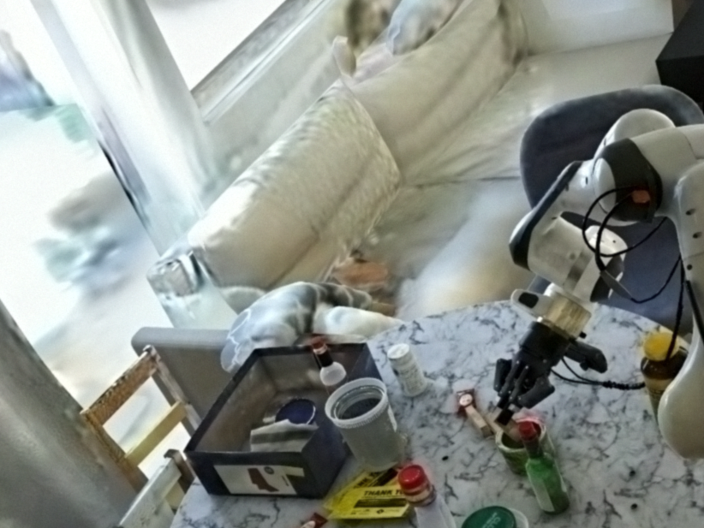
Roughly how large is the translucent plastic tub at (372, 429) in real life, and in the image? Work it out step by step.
Actual size ≈ 16.8 cm
Edges: (350, 381), (377, 471)
Size in pixels = √((377 - 350)² + (471 - 381)²) = 94 px
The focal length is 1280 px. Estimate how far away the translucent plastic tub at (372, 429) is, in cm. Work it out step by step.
Distance = focal length × actual size / size in pixels = 1280 × 16.8 / 94 = 228.8 cm
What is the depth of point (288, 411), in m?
2.46
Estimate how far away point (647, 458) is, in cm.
209.0
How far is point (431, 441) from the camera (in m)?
2.34
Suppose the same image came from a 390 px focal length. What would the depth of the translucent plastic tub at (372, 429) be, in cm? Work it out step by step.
Distance = focal length × actual size / size in pixels = 390 × 16.8 / 94 = 69.7 cm
